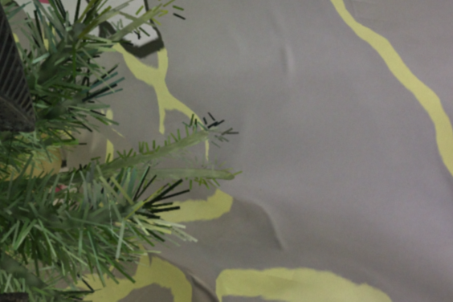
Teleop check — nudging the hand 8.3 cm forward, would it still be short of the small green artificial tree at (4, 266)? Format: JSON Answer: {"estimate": false}
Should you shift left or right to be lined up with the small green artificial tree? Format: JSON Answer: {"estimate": "left"}
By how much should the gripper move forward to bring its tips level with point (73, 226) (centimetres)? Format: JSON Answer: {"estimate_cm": 1.6}
